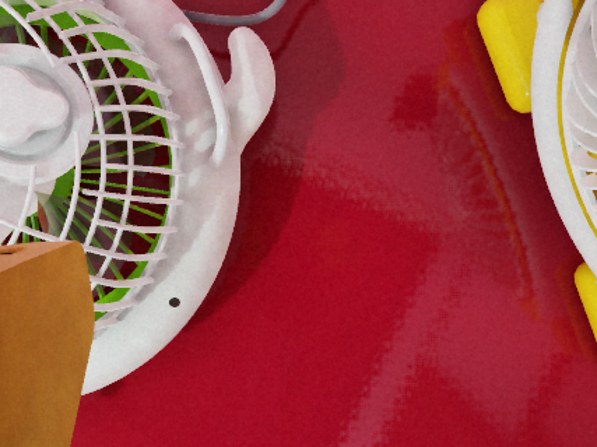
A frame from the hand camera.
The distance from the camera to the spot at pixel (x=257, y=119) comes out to 317 mm.
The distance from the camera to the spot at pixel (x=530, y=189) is 374 mm.
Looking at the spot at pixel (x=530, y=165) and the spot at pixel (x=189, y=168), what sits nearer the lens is the spot at pixel (x=189, y=168).
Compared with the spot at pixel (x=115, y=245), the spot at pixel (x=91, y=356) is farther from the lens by 54 mm.
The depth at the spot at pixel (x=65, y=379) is 73 mm.
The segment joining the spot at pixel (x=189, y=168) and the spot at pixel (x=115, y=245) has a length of 65 mm.
